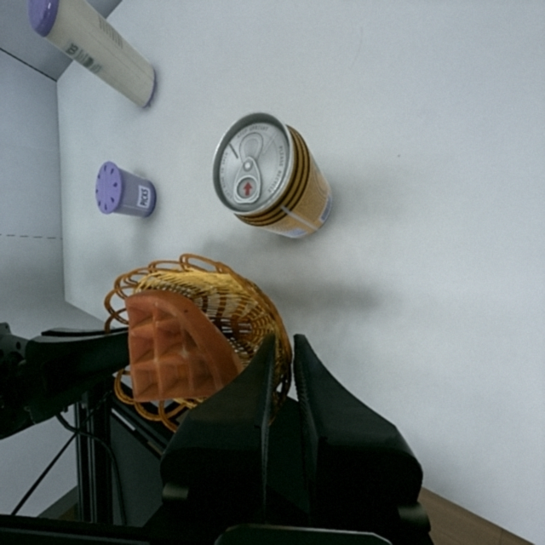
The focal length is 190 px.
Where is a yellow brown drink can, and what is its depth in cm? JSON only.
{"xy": [281, 171], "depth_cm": 9.9}
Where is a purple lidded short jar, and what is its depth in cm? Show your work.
Location: (134, 196)
Opposite edges: (131, 216), (138, 175)
Span in the image = sqrt((138 - 131)^2 + (216 - 175)^2) = 42 px
Real span: about 6.3 cm
Distance = focal length * real span / span in the image = 190 * 6.3 / 42 = 28.5 cm
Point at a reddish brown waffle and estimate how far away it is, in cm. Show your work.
Location: (168, 355)
Opposite edges: (180, 293), (189, 398)
Span in the image = sqrt((189 - 180)^2 + (398 - 293)^2) = 105 px
Real span: about 6.8 cm
Distance = focal length * real span / span in the image = 190 * 6.8 / 105 = 12.3 cm
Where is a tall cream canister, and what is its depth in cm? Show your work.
Location: (100, 48)
Opposite edges: (90, 71), (119, 32)
Span in the image = sqrt((119 - 90)^2 + (71 - 32)^2) = 49 px
Real span: about 6.3 cm
Distance = focal length * real span / span in the image = 190 * 6.3 / 49 = 24.4 cm
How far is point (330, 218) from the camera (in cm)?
17.8
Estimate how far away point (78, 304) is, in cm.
49.0
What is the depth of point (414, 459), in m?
0.04
